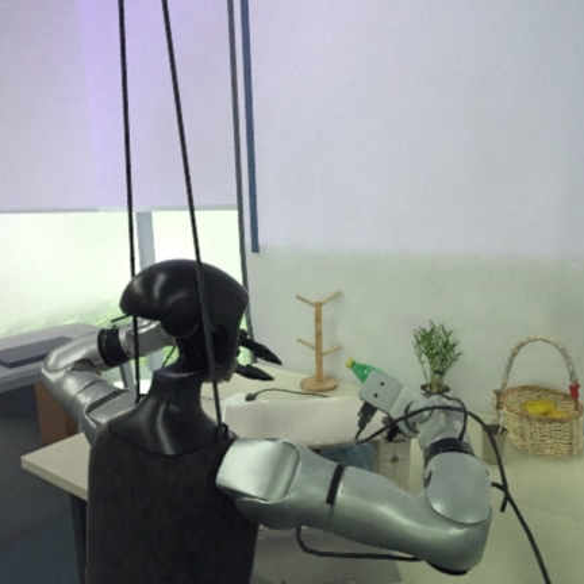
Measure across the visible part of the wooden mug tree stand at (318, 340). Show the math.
True span ≈ 27.5 cm
Edge pixels: (316, 300), (321, 393)
Span in pixels = √((321 - 316)² + (393 - 300)²) = 93 px
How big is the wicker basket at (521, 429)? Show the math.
True span ≈ 25.9 cm
Edge pixels: (535, 455), (540, 335)
Span in pixels = √((540 - 535)² + (455 - 335)²) = 120 px
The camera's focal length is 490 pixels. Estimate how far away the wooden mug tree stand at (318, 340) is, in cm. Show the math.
Distance from the camera = focal length × true span / span in pixels = 490 × 27.5 / 93 = 144.9 cm
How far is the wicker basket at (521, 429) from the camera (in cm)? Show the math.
Distance from the camera = focal length × true span / span in pixels = 490 × 25.9 / 120 = 105.8 cm
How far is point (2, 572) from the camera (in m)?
1.82
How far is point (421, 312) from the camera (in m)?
1.35
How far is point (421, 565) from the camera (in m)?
0.75
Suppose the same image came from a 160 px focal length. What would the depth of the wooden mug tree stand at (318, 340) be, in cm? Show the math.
Distance from the camera = focal length × true span / span in pixels = 160 × 27.5 / 93 = 47.3 cm
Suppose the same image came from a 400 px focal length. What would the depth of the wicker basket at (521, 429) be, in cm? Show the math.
Distance from the camera = focal length × true span / span in pixels = 400 × 25.9 / 120 = 86.3 cm
